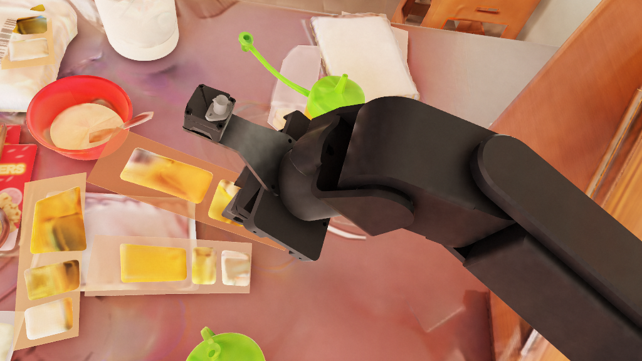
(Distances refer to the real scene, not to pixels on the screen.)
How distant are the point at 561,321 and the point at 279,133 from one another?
21.8 centimetres

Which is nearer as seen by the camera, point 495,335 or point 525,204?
point 525,204

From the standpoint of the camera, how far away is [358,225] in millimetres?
270

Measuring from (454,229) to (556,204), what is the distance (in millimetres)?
57

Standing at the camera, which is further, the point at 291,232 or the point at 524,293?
the point at 291,232

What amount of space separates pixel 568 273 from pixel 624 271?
0.094 feet

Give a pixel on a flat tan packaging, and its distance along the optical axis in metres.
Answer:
(185, 175), 0.379 metres

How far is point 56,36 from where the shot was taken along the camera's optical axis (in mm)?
521

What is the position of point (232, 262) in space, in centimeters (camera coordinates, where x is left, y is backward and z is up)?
(9.3, -44.2, -8.6)

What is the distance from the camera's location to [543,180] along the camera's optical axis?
23.7 centimetres

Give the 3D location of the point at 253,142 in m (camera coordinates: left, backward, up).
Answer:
(0.046, -0.288, 0.026)

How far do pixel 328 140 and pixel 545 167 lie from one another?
12.9 cm

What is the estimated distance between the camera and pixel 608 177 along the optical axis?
0.356m

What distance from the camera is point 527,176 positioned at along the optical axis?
23.5cm

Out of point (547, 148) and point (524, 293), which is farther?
point (547, 148)

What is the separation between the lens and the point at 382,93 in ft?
1.944

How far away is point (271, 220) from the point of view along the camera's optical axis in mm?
291

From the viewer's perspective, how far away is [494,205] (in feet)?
0.771
